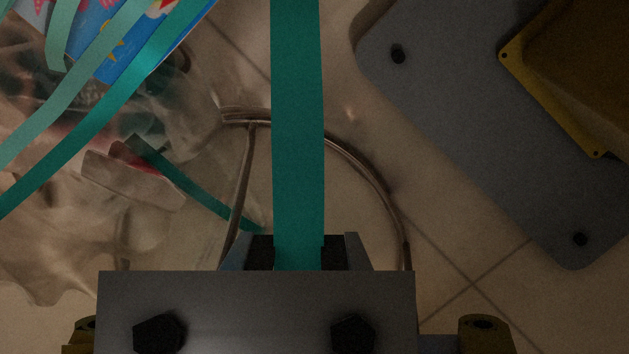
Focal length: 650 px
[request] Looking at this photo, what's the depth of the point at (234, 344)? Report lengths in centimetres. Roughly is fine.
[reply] 5 centimetres
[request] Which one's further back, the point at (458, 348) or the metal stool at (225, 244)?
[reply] The metal stool at (225, 244)
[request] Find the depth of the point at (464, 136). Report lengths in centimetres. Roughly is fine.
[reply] 82 centimetres
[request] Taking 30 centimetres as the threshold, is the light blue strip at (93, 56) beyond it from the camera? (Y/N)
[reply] Y
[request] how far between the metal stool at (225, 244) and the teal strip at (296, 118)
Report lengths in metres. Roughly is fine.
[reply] 0.38 metres
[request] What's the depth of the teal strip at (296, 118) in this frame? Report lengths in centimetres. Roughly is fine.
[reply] 19 centimetres
